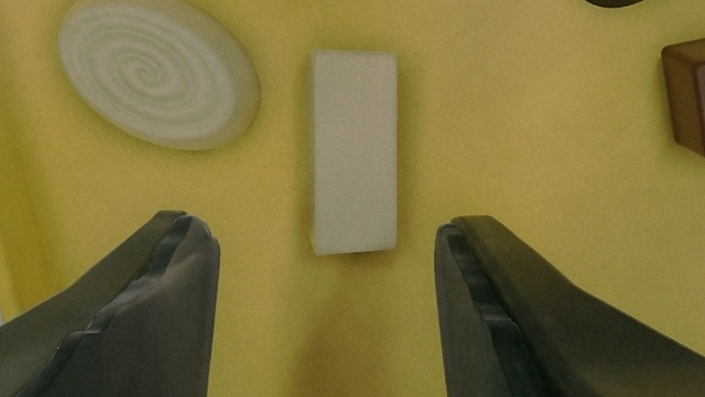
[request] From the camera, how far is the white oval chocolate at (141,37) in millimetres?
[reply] 183 mm
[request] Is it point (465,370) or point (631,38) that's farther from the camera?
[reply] Point (631,38)
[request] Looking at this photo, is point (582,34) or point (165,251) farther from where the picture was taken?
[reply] Point (582,34)
